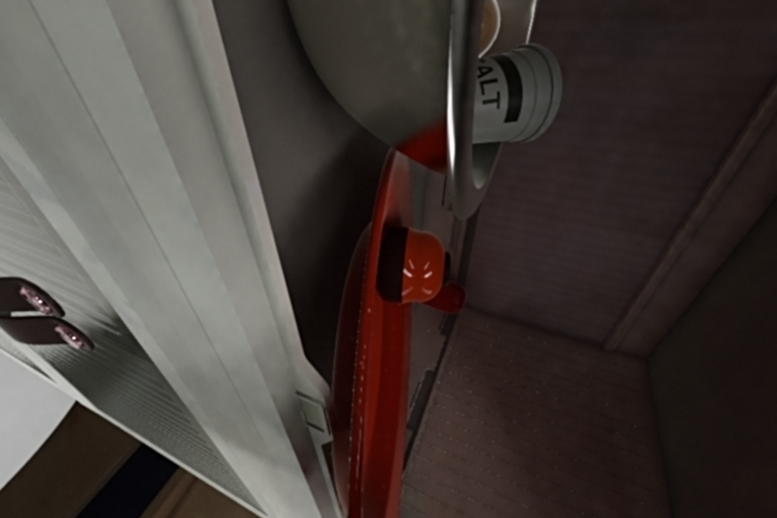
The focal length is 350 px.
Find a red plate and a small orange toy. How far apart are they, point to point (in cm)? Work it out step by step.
Red plate: at (372, 342), depth ≈ 24.9 cm
Small orange toy: at (401, 254), depth ≈ 21.6 cm
Difference in the image plane ≈ 6.5 cm
Depth difference = 24.9 - 21.6 = 3.3 cm
Total distance = √(difference in the image plane² + depth difference²) = √(6.5² + 3.3²) = 7.3 cm
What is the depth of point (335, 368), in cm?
14.6
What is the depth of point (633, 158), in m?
0.275
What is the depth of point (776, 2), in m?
0.200
